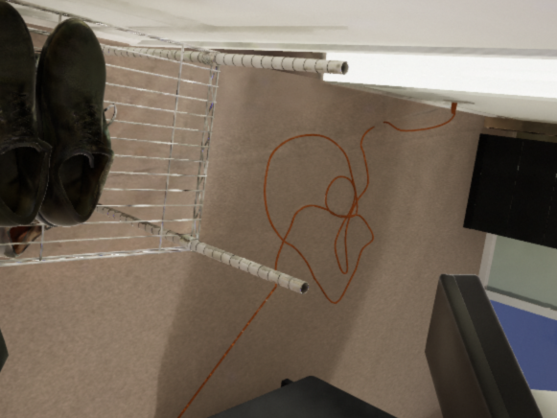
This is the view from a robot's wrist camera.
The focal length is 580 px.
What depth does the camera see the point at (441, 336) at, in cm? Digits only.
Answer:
10.7
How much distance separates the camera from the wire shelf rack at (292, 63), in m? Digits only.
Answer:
0.999
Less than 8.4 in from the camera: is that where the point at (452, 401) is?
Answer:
Yes
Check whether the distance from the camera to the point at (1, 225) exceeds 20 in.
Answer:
Yes
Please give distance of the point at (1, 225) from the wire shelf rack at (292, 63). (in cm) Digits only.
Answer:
53.3
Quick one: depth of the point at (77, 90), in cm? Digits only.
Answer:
85.1
